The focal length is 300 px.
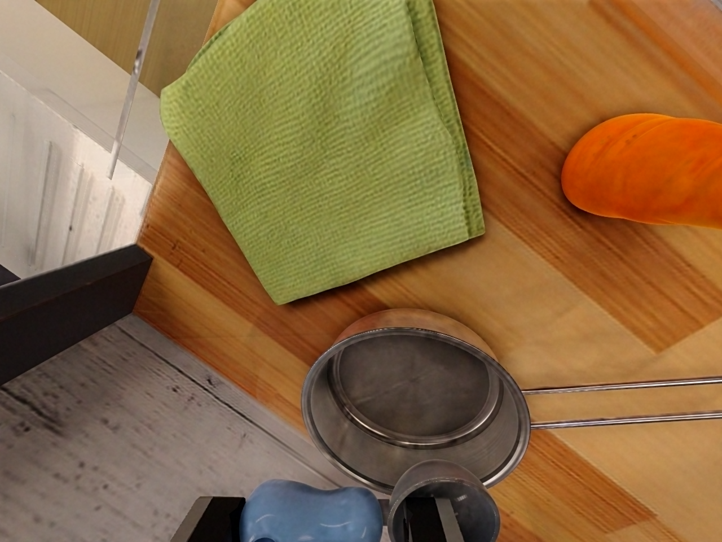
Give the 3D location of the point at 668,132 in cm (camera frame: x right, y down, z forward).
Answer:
(7.4, -3.3, 7.1)

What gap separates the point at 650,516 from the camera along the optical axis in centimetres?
15.6

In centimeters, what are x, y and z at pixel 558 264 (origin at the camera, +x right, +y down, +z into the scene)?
(7.9, -0.3, 11.8)

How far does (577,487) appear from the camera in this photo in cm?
15.9

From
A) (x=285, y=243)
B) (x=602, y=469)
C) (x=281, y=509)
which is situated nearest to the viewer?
(x=281, y=509)

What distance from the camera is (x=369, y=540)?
89 mm

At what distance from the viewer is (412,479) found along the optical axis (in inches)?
3.76

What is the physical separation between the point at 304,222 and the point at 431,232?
0.172 ft

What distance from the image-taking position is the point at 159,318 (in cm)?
17.7

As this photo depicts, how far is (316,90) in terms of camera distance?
0.10m

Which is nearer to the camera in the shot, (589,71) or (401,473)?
(589,71)

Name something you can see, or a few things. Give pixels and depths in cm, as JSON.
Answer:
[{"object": "green folded cloth", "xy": [320, 85], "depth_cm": 10.3}, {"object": "silver metal pan", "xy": [403, 405], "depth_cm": 16.0}]

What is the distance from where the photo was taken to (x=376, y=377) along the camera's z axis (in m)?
0.16

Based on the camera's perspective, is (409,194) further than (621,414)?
No

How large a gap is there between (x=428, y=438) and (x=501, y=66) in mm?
174

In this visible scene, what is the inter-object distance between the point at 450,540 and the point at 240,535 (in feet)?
0.21

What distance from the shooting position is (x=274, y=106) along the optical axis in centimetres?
11.0

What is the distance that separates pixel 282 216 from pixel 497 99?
91 millimetres
